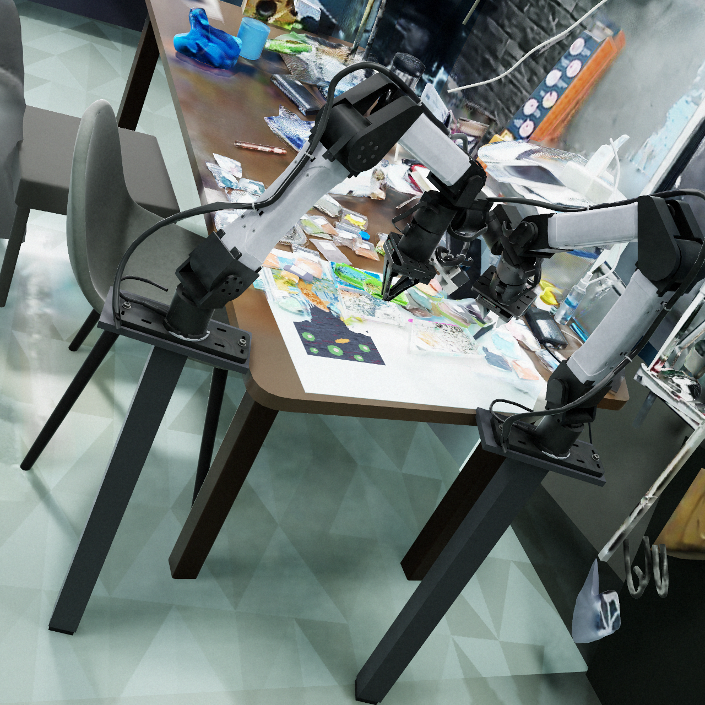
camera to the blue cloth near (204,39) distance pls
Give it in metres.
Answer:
2.32
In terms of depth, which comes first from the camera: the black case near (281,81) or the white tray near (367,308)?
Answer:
white tray
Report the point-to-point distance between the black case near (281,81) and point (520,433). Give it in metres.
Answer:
1.30
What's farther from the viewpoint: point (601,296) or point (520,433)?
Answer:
point (601,296)
